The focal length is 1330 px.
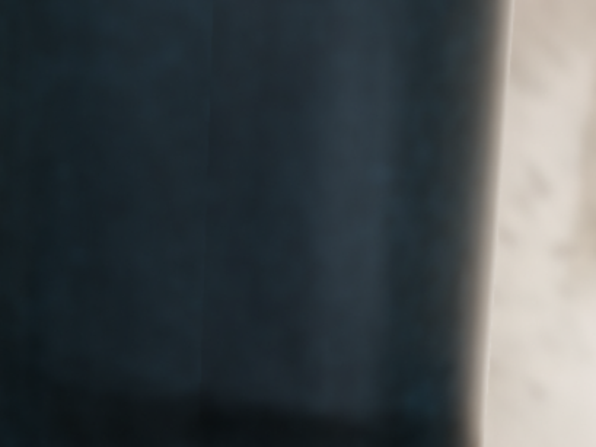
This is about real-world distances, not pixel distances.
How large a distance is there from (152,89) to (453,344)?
0.036m

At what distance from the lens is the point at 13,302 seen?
114 mm

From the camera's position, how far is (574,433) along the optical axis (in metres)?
0.180

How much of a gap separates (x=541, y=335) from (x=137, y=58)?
87 millimetres

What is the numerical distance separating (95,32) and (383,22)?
24 mm

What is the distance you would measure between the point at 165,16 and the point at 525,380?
0.091m

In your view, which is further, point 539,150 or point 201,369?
point 539,150

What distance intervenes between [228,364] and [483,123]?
0.103 ft

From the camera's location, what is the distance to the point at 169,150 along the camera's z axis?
0.109m

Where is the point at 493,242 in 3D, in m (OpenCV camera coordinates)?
(0.019, 0.002, 0.126)

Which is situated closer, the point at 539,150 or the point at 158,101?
the point at 158,101

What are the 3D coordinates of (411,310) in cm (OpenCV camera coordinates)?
(1.0, 0.8, 11.6)

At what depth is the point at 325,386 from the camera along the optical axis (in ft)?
0.373

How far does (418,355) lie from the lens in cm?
11.7

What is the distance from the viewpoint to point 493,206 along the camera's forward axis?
124 millimetres

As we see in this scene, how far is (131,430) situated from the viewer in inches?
4.44

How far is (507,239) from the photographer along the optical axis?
174mm

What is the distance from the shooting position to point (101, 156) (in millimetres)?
109

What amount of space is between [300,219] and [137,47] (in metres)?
0.019

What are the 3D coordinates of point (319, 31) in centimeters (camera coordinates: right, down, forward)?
(0.2, -1.6, 10.8)
